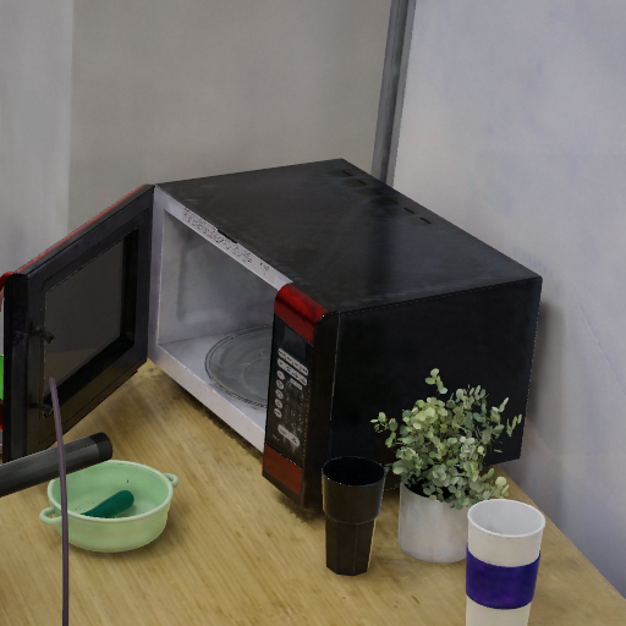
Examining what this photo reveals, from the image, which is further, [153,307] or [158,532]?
[153,307]

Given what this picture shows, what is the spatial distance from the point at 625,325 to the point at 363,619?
49.3 centimetres

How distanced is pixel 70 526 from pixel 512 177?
76.9 cm

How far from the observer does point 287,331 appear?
2.743 m

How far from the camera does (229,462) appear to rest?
9.634 ft

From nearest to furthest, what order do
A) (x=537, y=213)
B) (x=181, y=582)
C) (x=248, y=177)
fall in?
(x=181, y=582)
(x=537, y=213)
(x=248, y=177)

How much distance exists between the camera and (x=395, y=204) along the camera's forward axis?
9.999 ft

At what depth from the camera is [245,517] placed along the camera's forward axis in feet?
9.195

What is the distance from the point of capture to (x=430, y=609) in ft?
8.605

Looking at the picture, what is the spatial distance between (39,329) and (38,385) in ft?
0.255

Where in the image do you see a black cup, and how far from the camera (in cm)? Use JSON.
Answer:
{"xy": [353, 543], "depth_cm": 265.9}

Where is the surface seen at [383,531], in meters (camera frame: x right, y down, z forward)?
(0.089, 0.276, 2.789)

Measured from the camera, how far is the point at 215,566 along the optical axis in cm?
268.9

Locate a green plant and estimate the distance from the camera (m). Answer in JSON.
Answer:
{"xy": [430, 497], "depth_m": 2.675}

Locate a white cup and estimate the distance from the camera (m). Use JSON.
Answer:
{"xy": [490, 589], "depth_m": 2.501}

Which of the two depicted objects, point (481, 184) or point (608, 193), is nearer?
point (608, 193)

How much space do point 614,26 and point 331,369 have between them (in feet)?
1.789

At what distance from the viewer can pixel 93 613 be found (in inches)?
101.51

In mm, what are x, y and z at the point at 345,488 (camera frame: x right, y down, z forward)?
(38, 208, 2621)

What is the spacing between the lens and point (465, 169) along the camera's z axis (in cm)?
309.4
